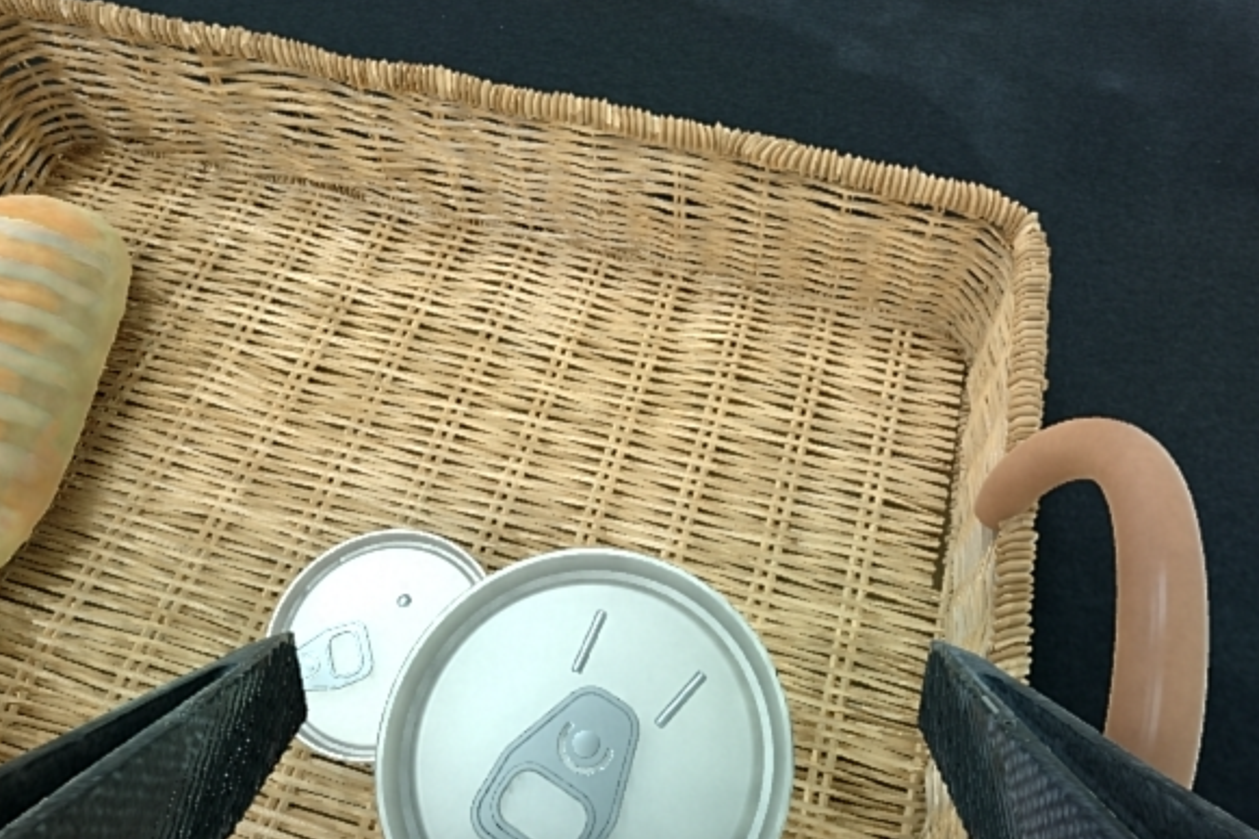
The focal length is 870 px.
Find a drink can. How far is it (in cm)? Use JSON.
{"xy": [525, 751], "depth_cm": 11.1}
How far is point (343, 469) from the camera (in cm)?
28.6
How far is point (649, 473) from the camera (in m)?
0.29
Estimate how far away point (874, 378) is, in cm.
30.4
